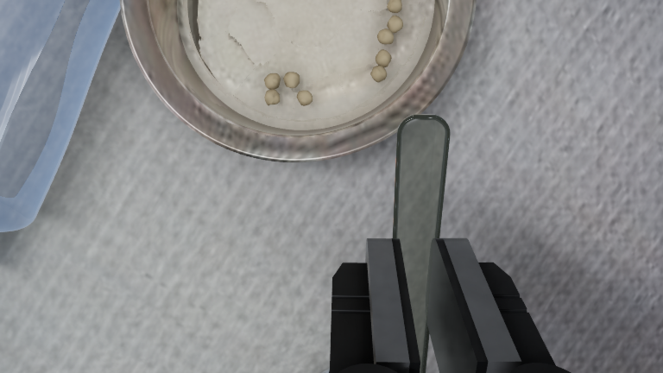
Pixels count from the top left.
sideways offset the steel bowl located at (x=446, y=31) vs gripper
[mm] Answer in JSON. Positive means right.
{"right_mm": 26}
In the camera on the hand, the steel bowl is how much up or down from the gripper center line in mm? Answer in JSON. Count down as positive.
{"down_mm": -28}
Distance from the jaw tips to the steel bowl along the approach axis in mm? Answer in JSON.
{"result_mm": 123}
